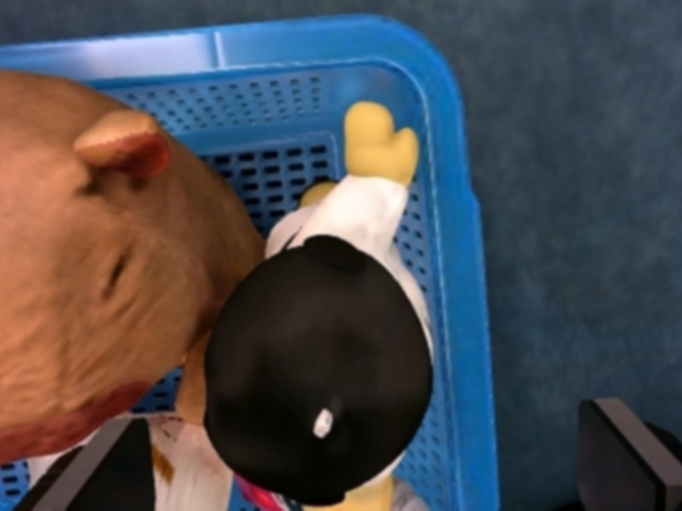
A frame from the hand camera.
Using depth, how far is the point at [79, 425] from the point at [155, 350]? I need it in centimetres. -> ~3.1cm
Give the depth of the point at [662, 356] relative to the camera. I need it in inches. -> ~15.7in
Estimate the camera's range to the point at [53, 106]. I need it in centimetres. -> ~19.6cm
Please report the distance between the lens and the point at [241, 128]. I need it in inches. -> ~13.8in
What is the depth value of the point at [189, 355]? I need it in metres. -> ~0.264m
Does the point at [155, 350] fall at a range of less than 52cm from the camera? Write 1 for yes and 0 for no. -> 1
